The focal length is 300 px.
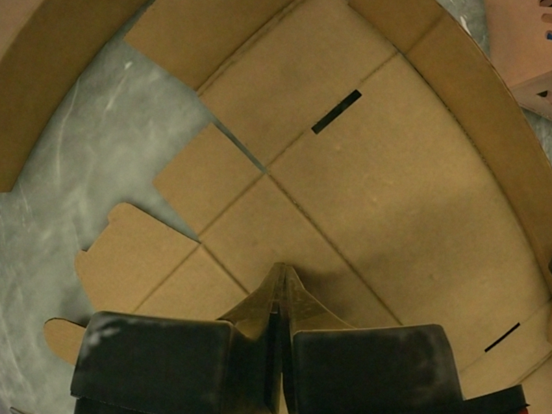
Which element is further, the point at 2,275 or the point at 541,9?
the point at 2,275

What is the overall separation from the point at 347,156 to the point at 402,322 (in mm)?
99

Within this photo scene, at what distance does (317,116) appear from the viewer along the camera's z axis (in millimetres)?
140

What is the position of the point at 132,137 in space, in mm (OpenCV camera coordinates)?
(-80, -39, 151)

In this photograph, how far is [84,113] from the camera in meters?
0.15

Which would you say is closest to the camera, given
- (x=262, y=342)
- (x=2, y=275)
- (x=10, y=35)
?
(x=262, y=342)

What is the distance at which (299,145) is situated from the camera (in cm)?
14.4

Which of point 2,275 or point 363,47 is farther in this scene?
point 2,275

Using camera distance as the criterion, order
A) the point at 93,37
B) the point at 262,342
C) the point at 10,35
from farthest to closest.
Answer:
1. the point at 93,37
2. the point at 10,35
3. the point at 262,342

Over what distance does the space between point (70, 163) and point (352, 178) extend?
0.16m

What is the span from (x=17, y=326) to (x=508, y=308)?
352mm

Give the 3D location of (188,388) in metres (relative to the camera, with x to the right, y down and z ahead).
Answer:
(-0.010, 0.020, 0.028)

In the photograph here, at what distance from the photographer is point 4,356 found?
0.542 feet

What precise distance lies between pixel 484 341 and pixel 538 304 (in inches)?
1.76

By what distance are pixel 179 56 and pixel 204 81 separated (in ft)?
0.07

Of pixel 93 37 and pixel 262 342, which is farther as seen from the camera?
pixel 93 37

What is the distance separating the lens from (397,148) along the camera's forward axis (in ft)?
0.45

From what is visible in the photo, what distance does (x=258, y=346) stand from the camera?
59 mm

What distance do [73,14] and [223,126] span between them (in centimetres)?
10.6

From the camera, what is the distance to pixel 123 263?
0.15 metres

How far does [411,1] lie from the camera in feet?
0.29

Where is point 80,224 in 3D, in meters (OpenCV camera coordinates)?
(-0.118, 0.009, 0.155)

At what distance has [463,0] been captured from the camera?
0.461 ft
